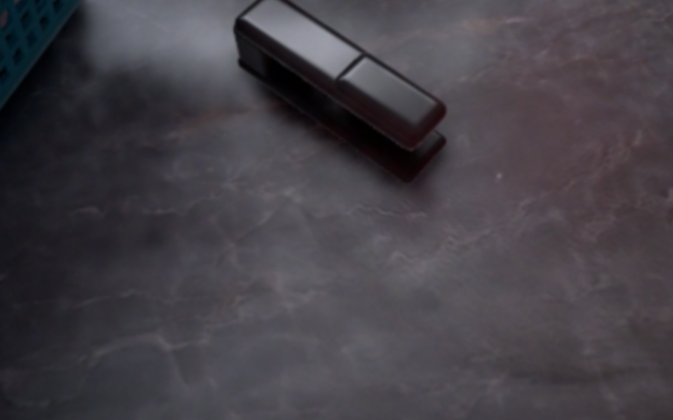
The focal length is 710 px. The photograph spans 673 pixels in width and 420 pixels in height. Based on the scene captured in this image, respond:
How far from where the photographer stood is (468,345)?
0.276 metres

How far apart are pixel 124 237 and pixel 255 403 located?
0.090 meters

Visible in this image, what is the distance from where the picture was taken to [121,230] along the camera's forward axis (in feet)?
0.990

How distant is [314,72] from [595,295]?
0.148m

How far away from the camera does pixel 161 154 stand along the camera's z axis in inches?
12.50

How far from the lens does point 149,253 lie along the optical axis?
0.974 ft

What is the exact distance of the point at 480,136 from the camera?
1.043ft

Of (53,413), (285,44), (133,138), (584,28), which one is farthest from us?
(584,28)

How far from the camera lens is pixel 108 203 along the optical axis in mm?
308

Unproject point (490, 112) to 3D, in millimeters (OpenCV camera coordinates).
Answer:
(72, -45, 323)

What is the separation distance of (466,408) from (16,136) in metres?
0.228

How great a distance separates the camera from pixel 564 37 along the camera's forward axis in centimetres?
34.2

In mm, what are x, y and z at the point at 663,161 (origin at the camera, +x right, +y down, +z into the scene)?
(147, -22, 310)

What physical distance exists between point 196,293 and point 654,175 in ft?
0.673

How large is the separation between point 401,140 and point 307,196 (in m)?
0.051

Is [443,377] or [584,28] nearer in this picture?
[443,377]

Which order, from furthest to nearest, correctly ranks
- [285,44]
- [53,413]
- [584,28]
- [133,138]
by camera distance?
[584,28]
[133,138]
[285,44]
[53,413]

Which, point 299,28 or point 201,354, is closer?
point 201,354

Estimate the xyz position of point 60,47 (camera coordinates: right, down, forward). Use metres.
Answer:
(-0.132, -0.078, 0.345)

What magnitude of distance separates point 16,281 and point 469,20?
238 millimetres

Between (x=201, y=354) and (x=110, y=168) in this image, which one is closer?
(x=201, y=354)

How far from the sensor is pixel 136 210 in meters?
0.306

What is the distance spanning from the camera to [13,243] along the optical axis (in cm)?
30.0
